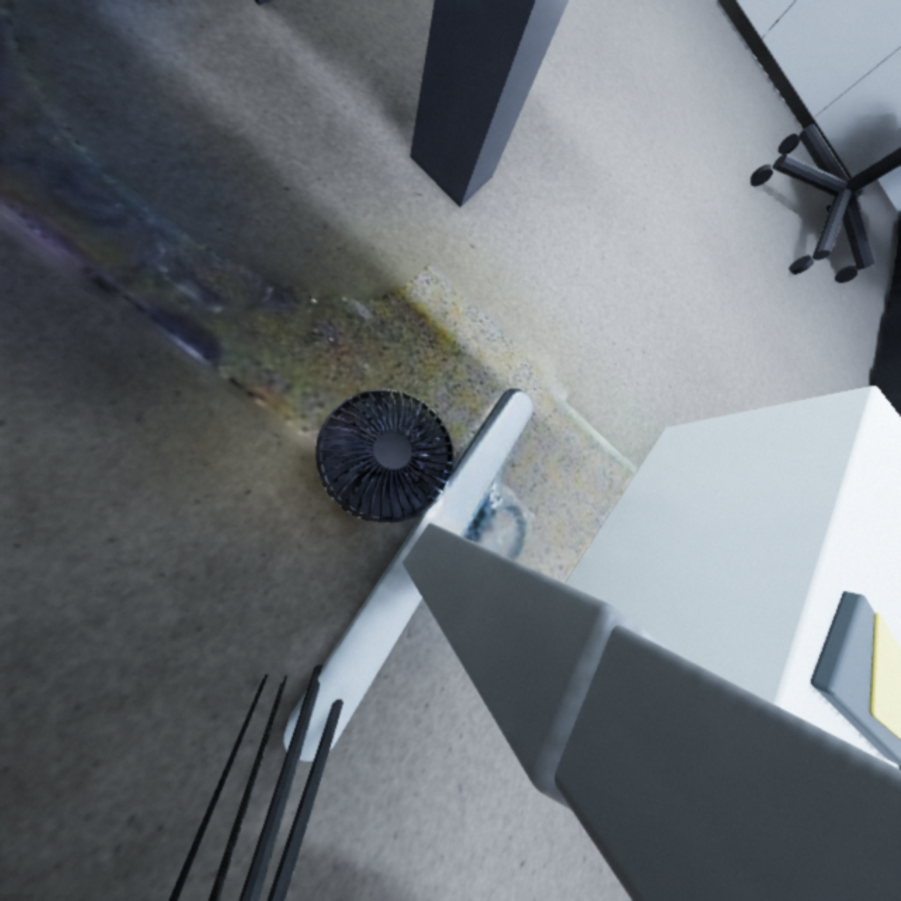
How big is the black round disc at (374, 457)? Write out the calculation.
Physical span: about 20.2 cm
Edge pixels: (316, 467), (451, 444)
Span in the image = sqrt((451 - 316)^2 + (467 - 444)^2) = 137 px
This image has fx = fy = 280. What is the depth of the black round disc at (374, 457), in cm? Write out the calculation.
Depth = focal length * physical span / span in the image = 280 * 20.2 / 137 = 41.3 cm
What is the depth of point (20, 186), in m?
0.38
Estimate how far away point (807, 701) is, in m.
0.28
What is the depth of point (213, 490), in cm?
40.6
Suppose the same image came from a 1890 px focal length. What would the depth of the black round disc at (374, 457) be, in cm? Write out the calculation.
Depth = focal length * physical span / span in the image = 1890 * 20.2 / 137 = 278.7 cm
